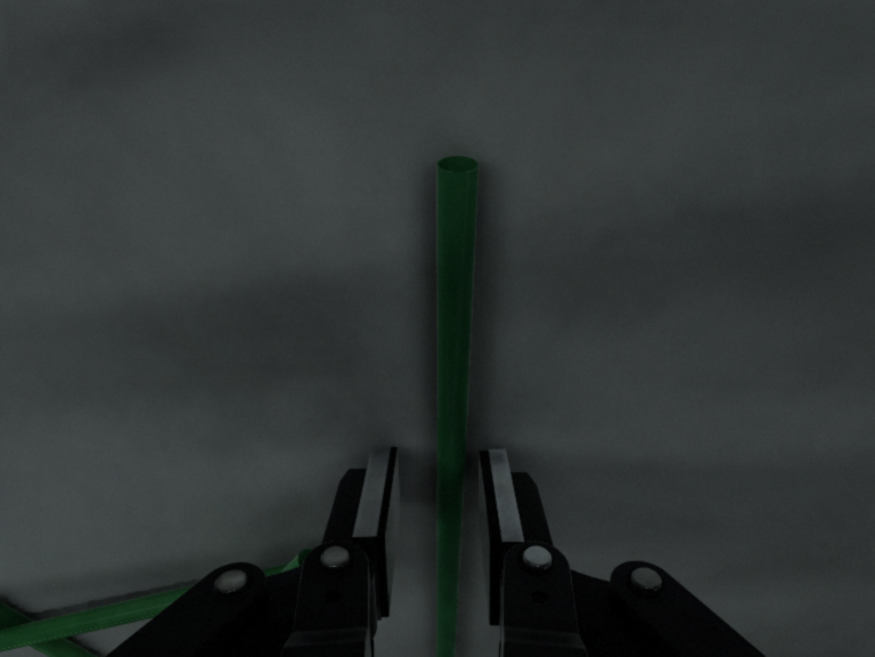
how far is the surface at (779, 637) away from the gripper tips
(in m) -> 0.157
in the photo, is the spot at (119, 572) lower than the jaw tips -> Yep.
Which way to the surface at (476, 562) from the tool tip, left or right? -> right
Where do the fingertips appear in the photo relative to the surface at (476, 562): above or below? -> Above.
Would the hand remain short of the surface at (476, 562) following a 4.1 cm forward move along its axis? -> Nope.
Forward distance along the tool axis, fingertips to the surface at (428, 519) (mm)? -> 11
